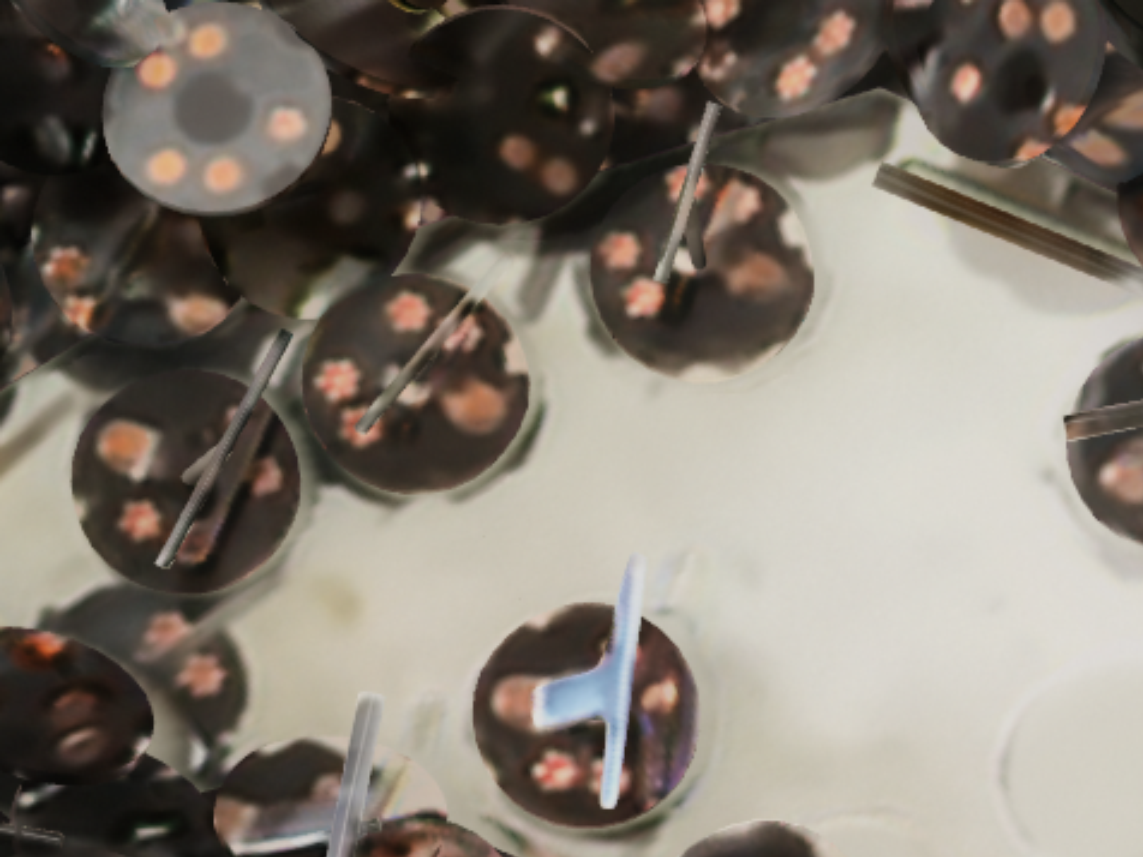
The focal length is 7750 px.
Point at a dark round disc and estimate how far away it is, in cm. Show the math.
Pixel: (435, 385)
Endpoints: (305, 406), (525, 361)
Span in pixels = √((525 − 305)² + (406 − 361)²) = 225 px
Actual span ≈ 2.5 cm
Distance = focal length × actual span / span in pixels = 7750 × 2.5 / 225 = 86.1 cm
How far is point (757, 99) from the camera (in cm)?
87.6
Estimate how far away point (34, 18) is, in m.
0.844
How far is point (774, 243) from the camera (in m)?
0.880
